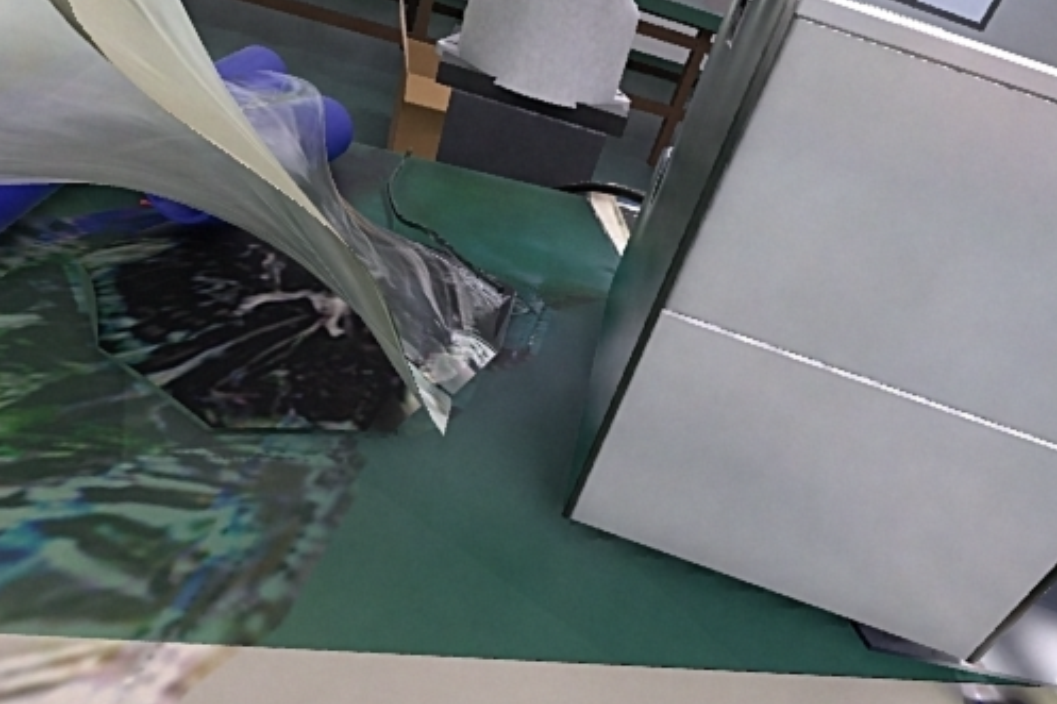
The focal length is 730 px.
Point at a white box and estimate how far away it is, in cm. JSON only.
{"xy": [898, 218], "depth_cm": 15.7}
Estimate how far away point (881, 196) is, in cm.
15.6
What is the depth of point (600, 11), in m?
0.609
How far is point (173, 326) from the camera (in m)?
0.234
